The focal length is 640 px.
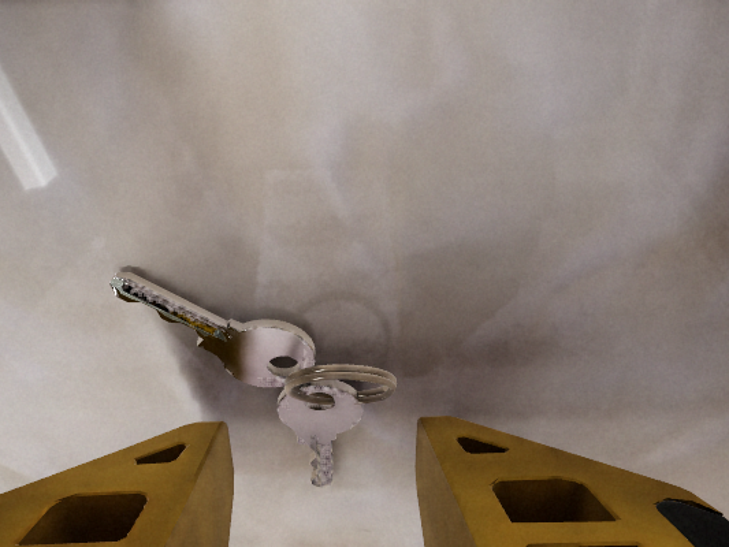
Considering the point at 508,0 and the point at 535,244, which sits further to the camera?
the point at 535,244

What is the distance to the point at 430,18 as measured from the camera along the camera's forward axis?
0.061m

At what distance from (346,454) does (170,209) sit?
0.058 m

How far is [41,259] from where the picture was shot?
0.078 meters

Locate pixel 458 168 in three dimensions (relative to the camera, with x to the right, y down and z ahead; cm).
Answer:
(1.1, -1.2, 7.2)

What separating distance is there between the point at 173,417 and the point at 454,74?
0.229ft

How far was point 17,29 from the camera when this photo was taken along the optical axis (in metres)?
0.059

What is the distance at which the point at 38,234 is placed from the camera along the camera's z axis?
76 millimetres

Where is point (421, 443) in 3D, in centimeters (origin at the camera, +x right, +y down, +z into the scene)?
(0.8, 2.4, 9.0)

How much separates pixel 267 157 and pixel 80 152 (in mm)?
20

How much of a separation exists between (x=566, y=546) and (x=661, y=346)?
0.046 metres

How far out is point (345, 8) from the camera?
60 millimetres

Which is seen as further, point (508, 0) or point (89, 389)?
point (89, 389)

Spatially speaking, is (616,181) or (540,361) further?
(540,361)

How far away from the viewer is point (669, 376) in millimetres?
101

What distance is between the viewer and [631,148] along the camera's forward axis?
72 millimetres

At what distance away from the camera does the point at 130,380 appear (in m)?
0.095
